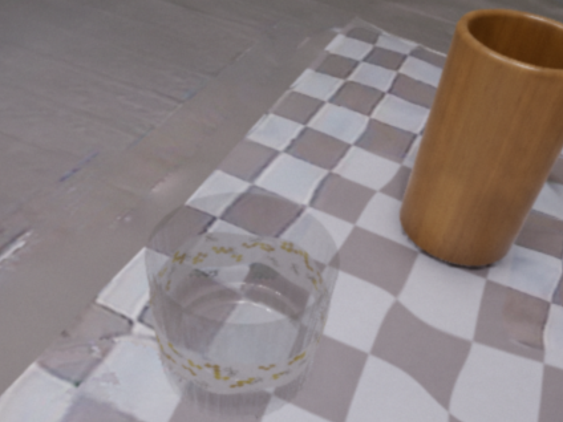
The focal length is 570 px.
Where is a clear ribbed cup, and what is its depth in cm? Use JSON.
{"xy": [263, 281], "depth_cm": 27.3}
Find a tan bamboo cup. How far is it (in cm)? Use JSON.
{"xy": [458, 218], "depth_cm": 30.4}
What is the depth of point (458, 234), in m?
0.311
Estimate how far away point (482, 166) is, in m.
0.280
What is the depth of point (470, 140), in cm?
27.5
